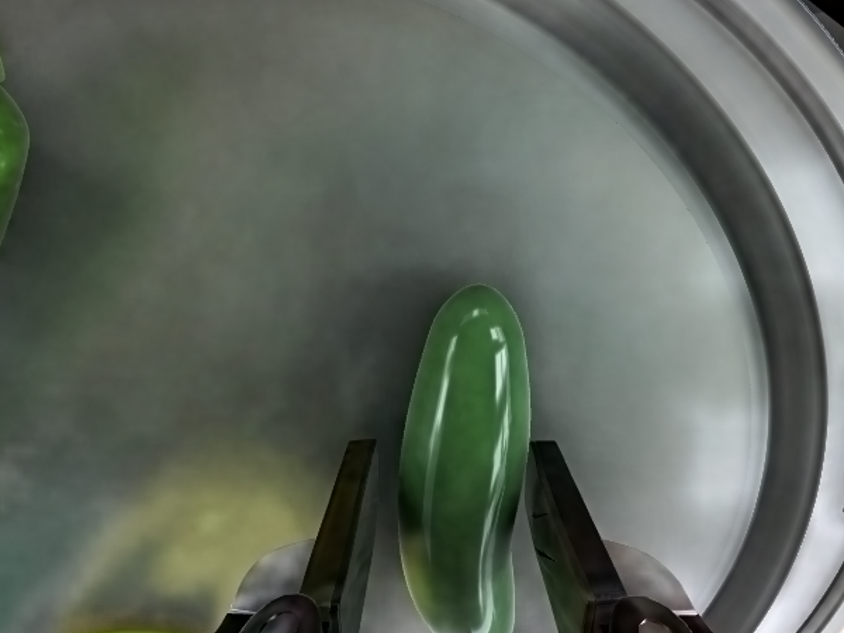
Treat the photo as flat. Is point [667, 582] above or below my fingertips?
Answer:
below
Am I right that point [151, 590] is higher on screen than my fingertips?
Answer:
no
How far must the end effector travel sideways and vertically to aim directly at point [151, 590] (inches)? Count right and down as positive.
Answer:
-3.9, 2.1
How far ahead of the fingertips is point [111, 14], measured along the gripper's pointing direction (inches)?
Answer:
0.2
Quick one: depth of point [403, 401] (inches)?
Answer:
3.9
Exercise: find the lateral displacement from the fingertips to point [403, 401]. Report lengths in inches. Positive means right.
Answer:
-0.6
